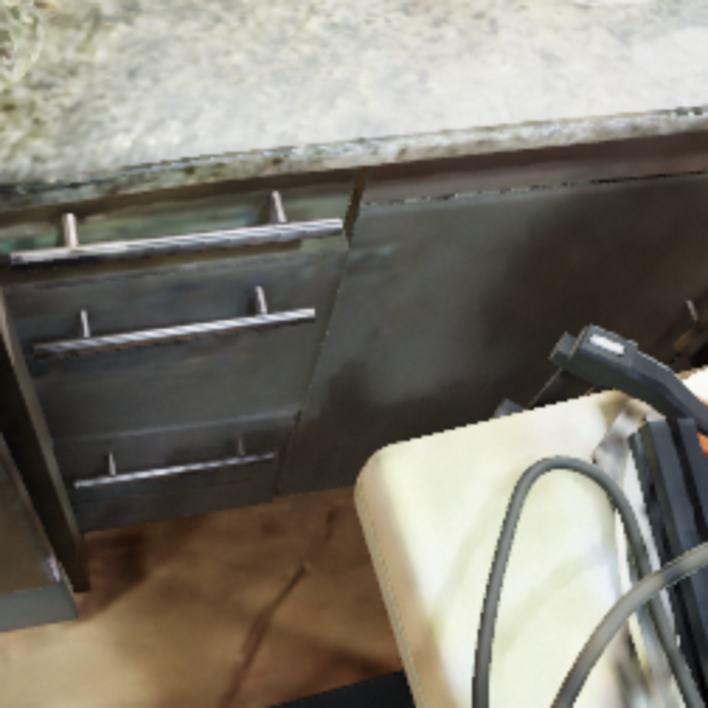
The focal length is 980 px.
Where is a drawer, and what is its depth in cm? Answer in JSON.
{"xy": [206, 316], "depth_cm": 74.1}
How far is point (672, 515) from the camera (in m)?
0.475
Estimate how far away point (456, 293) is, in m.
0.803
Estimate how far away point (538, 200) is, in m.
0.694
